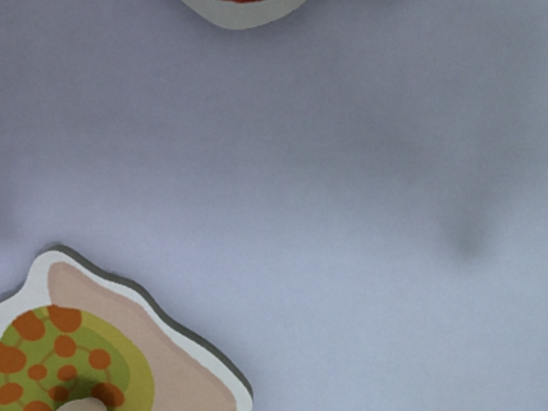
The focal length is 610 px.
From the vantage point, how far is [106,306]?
4.42 inches

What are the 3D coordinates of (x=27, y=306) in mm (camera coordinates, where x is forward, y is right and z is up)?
(112, -46, -19)

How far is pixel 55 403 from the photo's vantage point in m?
0.118

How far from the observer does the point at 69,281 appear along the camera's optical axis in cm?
11.1

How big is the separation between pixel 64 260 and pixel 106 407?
3.1 cm

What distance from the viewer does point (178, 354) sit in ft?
0.377

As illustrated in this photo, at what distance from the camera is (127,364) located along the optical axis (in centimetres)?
11.5

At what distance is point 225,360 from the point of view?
11.7cm

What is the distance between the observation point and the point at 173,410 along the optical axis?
4.65 inches

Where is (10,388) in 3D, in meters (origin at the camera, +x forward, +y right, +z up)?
(0.117, -0.051, -0.036)

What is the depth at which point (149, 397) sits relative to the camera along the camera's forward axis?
11.7cm

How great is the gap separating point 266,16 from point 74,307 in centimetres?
6.3

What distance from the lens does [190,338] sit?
0.375ft

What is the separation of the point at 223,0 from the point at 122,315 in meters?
0.059

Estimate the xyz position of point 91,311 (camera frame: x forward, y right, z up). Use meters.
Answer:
(0.113, -0.034, -0.020)
